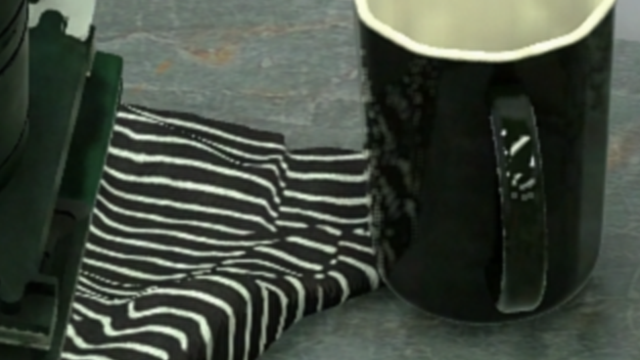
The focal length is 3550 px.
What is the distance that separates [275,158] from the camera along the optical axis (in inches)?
49.46

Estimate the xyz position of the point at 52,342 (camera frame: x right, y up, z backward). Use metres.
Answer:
(-0.063, -0.038, -0.831)

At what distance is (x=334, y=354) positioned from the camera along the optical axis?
1180mm

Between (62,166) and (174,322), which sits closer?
(62,166)

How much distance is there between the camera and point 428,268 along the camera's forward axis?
1171 mm

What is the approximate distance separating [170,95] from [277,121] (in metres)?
0.044

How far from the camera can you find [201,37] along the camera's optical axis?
1.335 metres

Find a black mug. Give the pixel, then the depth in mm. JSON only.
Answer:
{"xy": [481, 223], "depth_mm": 1153}

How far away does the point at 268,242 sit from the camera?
1.209m

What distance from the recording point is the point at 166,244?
1217mm

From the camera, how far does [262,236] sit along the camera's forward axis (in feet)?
3.979

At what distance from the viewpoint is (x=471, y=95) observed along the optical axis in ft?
3.679

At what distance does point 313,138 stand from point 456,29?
9.9 cm

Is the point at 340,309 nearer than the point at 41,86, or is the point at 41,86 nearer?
the point at 41,86

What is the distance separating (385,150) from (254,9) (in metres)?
0.207

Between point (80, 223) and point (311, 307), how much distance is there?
13.70 inches

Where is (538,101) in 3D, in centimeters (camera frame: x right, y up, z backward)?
(7.0, 2.5, -112.7)
